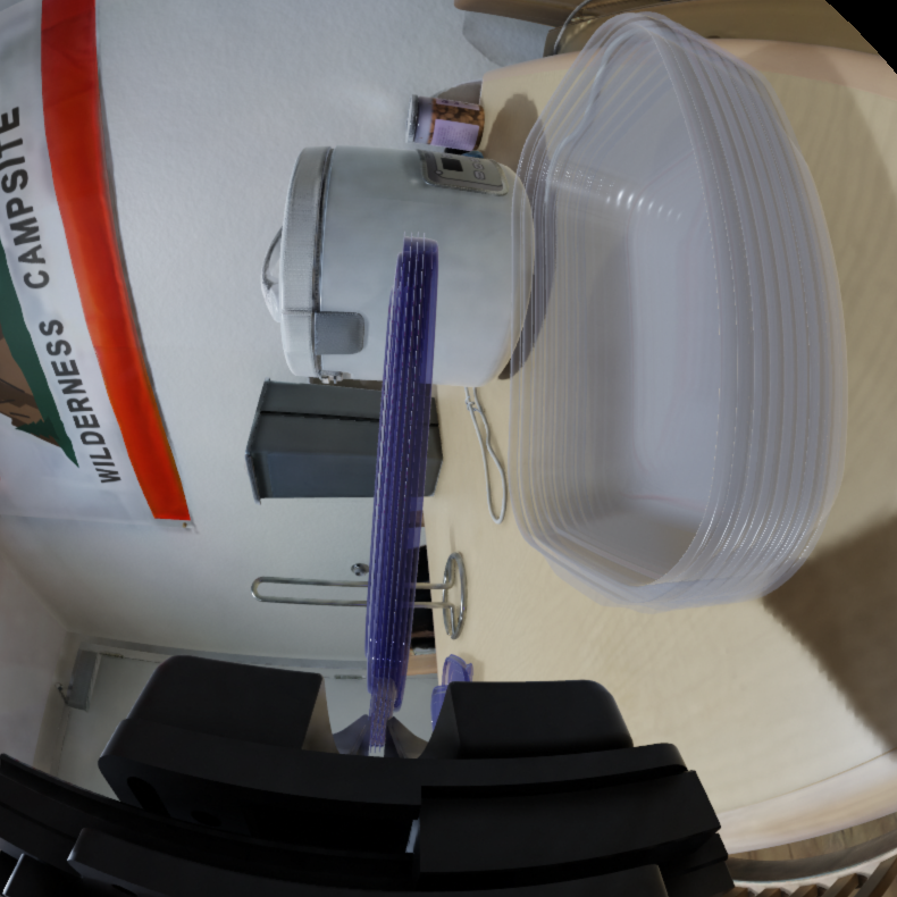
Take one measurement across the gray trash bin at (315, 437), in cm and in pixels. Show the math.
True size: about 23.6 cm
Edges: (307, 498), (316, 383)
Size in pixels = sqrt((316 - 307)^2 + (498 - 383)^2) = 115 px
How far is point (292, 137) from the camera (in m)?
0.605
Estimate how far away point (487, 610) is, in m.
0.528
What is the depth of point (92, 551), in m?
1.492
